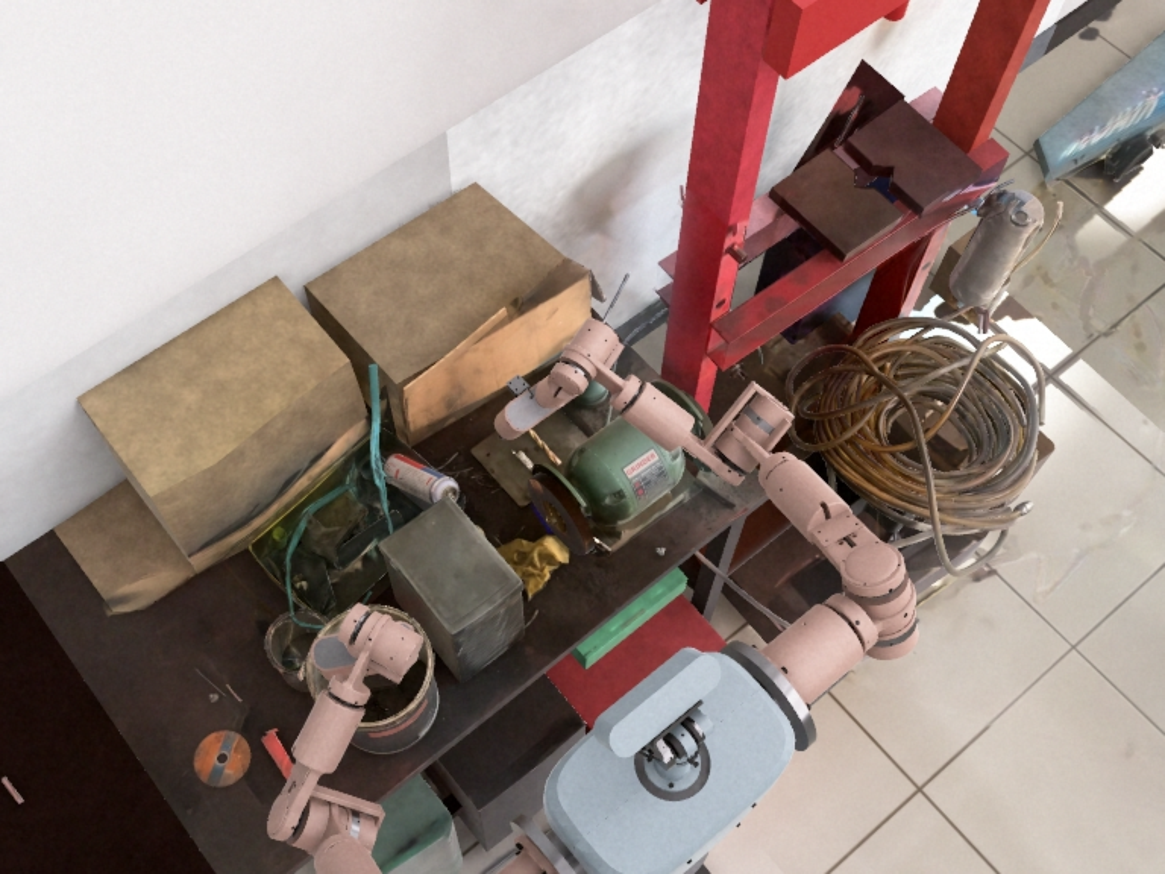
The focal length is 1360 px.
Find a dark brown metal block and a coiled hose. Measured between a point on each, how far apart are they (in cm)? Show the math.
Dark brown metal block: at (933, 169), depth ≈ 262.9 cm
Coiled hose: at (851, 437), depth ≈ 286.1 cm
Difference in the image plane ≈ 53.0 cm
Depth difference = 286.1 - 262.9 = 23.2 cm
Total distance = √(difference in the image plane² + depth difference²) = √(53.0² + 23.2²) = 57.9 cm
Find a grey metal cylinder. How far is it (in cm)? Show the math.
Pixel: (979, 284)
Opposite edges: (974, 233), (1017, 262)
Size in pixels = √((1017 - 974)² + (262 - 233)²) = 52 px
Real size ≈ 10.4 cm
Distance from the camera = focal length · real size / size in pixels = 1360 · 10.4 / 52 = 272.0 cm
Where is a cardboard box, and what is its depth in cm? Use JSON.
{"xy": [272, 411], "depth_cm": 216.3}
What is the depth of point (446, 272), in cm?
237.0
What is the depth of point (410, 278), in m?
2.362
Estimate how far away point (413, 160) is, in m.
2.305
